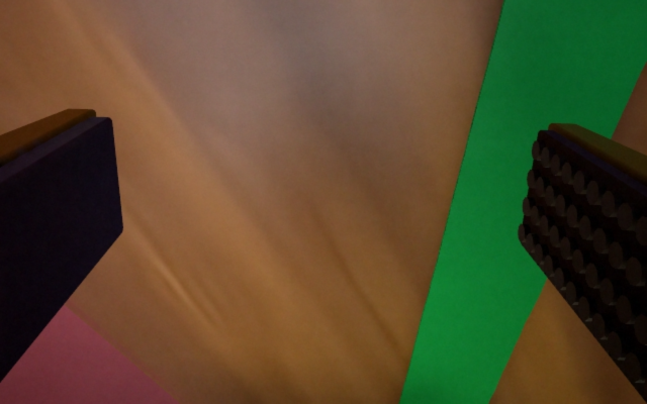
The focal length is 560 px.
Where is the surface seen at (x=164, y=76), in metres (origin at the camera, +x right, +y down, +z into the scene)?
(-0.053, -0.042, 0.185)

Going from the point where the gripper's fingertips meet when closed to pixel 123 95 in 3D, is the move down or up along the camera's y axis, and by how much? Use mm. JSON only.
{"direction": "up", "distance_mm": 30}

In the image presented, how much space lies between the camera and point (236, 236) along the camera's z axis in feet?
0.768

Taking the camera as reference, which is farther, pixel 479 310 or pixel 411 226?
pixel 479 310

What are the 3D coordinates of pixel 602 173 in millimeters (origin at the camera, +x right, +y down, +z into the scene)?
(35, -4, 70)

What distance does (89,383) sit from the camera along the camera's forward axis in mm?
1653

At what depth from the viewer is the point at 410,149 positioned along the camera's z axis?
0.204 m

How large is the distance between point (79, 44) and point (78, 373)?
1.664m

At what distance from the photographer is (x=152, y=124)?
0.198 m

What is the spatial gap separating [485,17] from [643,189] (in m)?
0.122

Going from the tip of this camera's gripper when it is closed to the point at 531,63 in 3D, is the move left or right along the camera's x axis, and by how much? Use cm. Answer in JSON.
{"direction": "right", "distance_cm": 6.6}

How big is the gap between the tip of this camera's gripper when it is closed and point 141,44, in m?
0.105

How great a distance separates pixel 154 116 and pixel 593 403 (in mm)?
286

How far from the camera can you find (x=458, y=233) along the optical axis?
0.748 feet

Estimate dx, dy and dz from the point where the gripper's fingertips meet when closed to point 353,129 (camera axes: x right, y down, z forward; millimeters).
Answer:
(11, -19, 97)

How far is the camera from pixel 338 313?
0.267 meters

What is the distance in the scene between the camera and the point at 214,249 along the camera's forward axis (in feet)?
0.785

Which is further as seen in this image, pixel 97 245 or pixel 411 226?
pixel 411 226

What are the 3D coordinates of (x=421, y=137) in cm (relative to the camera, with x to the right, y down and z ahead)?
(3.5, -2.3, 20.1)

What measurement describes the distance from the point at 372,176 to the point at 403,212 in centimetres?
2.3

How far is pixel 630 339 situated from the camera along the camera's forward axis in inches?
2.48

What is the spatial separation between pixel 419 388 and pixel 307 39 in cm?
20.8

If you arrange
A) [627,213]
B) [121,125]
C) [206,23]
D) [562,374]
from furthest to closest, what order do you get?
[562,374] → [121,125] → [206,23] → [627,213]

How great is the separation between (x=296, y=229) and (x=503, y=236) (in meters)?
0.085

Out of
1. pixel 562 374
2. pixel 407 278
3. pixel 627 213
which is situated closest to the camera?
pixel 627 213

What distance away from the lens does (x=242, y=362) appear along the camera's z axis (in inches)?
11.60

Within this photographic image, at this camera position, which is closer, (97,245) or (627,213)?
(627,213)
